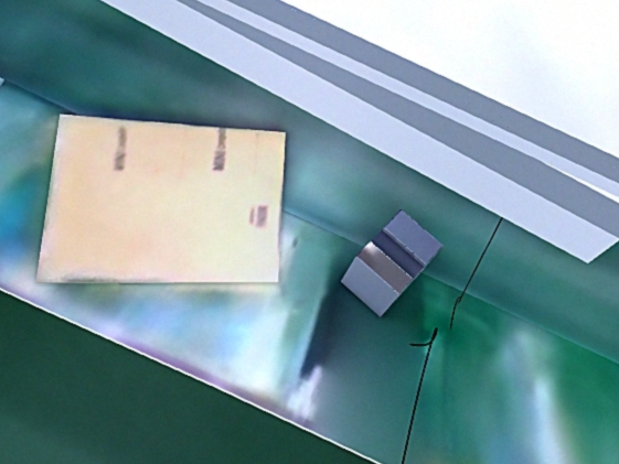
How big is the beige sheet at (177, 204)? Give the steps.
Real size: about 51.2 cm
Endpoints: (47, 198), (281, 210)
Apparent size = sqrt((281 - 47)^2 + (210 - 198)^2) = 234 px
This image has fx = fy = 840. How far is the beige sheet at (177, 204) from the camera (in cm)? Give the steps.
Depth = focal length * real size / apparent size = 840 * 51.2 / 234 = 183.8 cm
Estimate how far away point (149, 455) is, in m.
2.415
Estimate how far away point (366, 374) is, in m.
1.812
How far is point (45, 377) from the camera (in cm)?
244.9
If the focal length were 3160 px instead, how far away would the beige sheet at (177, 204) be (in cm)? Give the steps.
Depth = focal length * real size / apparent size = 3160 * 51.2 / 234 = 691.4 cm
